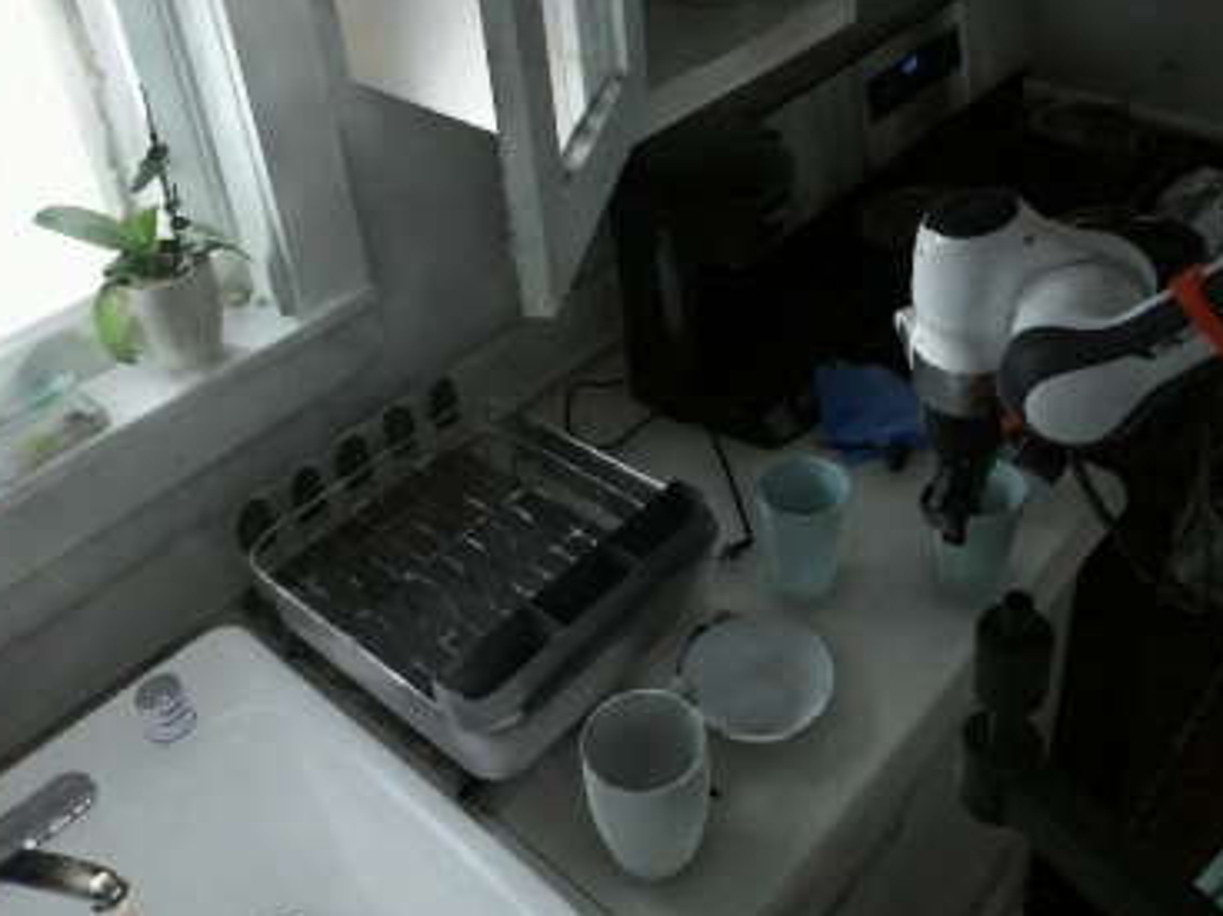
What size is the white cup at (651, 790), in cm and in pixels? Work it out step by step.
Actual span ~ 14.7 cm
Edges: (631, 689), (669, 875)
Apparent span = sqrt((669 - 631)**2 + (875 - 689)**2) = 190 px
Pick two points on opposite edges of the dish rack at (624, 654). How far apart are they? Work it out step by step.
Actual span ~ 32.6 cm
Edges: (346, 672), (586, 446)
Apparent span = sqrt((586 - 346)**2 + (672 - 446)**2) = 330 px
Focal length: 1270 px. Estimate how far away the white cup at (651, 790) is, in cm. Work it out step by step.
Distance = focal length * actual span / apparent span = 1270 * 14.7 / 190 = 98.3 cm
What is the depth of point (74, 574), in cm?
119.3
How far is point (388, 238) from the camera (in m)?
1.351
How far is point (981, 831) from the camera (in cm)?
148.0
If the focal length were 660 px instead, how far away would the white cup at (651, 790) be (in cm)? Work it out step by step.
Distance = focal length * actual span / apparent span = 660 * 14.7 / 190 = 51.1 cm
